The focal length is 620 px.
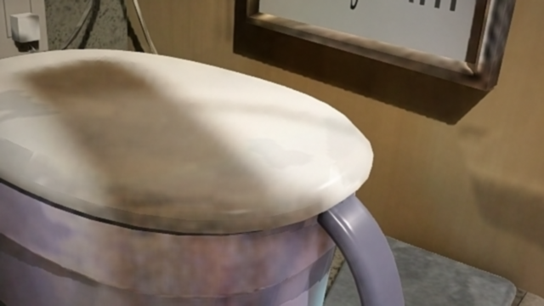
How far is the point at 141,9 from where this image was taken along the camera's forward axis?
83.1 cm

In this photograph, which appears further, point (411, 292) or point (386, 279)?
point (411, 292)

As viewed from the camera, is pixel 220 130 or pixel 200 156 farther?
pixel 220 130

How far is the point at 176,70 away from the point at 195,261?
133 mm

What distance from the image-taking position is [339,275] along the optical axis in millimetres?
595

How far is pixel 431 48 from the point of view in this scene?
1.925 ft

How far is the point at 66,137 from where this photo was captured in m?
0.235

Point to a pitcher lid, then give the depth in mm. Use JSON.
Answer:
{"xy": [62, 103], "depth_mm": 263}

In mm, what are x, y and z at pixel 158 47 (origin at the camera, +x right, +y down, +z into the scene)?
(-151, -141, 832)

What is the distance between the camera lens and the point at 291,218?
0.214 metres

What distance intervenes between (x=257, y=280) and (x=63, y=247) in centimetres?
7.2

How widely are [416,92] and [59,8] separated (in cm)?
44.5

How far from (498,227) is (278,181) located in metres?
0.456

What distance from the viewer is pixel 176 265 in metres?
0.213

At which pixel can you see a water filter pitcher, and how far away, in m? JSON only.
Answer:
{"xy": [219, 274], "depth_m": 0.216}

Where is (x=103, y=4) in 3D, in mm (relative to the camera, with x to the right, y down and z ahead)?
(-221, -194, 816)

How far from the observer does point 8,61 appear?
32.5cm

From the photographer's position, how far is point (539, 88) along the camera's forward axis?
55.0 cm
